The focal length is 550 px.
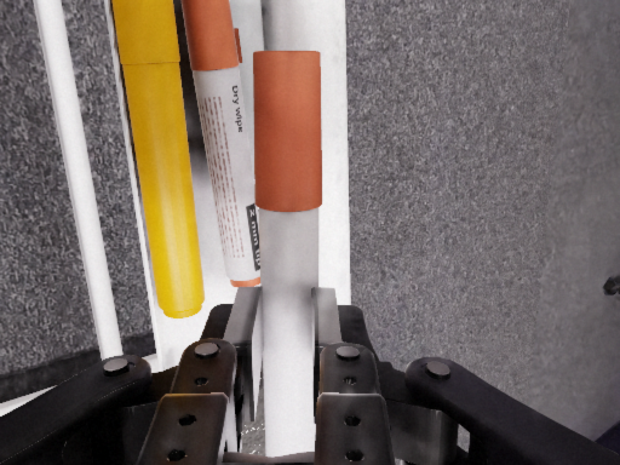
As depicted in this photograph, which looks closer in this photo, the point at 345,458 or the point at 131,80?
the point at 345,458

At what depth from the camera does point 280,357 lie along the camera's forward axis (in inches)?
6.43

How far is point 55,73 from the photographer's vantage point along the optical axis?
731mm

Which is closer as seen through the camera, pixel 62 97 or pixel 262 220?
pixel 262 220

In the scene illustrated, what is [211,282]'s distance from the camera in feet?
0.816

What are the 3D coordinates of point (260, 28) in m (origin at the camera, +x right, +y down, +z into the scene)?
(-0.021, -0.086, 0.230)

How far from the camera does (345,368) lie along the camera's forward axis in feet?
0.369

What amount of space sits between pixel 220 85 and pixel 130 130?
0.040m

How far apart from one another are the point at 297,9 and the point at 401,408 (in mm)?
167

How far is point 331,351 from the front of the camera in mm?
120

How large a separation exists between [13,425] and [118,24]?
14.2 cm

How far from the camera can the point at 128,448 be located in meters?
0.113

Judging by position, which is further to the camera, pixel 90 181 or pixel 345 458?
pixel 90 181

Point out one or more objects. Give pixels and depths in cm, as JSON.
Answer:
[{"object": "yellow-orange marker", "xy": [162, 182], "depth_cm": 20.5}]

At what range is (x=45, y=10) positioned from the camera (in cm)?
70.5

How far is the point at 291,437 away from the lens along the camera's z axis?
6.73 inches

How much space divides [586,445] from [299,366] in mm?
88

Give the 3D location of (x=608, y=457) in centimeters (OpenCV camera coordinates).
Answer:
(4.8, 3.6, 8.8)
